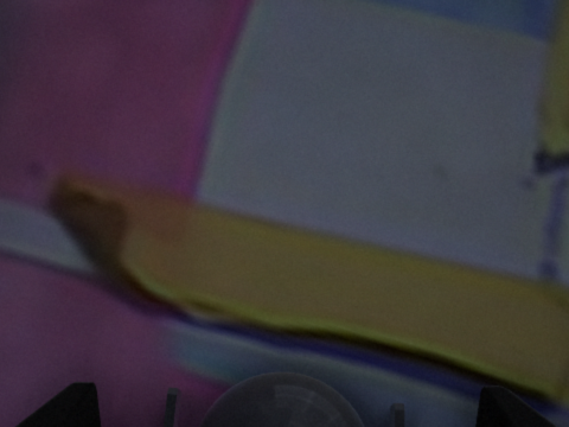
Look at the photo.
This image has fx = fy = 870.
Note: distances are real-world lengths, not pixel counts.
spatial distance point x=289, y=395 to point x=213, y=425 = 0.010 metres
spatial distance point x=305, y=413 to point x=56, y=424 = 0.031 metres
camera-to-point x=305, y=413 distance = 0.109 metres
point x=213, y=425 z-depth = 0.111 metres
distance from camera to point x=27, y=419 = 0.096 metres
